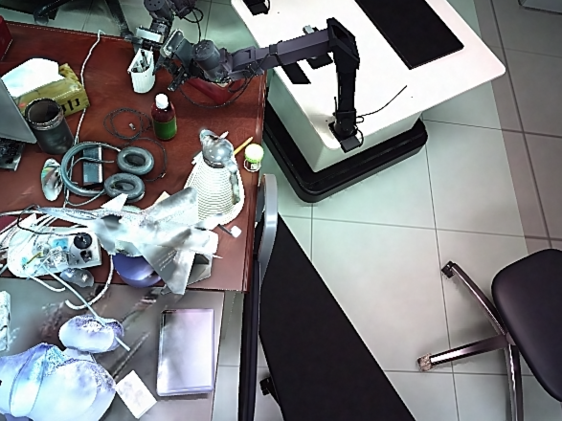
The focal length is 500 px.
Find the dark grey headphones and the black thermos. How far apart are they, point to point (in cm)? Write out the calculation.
Dark grey headphones: at (118, 185), depth ~ 126.3 cm
Black thermos: at (46, 120), depth ~ 128.8 cm
Offset across the image ~ 25.7 cm
Depth offset = 128.8 - 126.3 = 2.5 cm
Total distance = sqrt(offset across the image**2 + depth offset**2) = sqrt(25.7**2 + 2.5**2) = 25.8 cm
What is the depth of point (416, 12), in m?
1.872
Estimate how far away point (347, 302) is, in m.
1.976
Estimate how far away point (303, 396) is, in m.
1.354
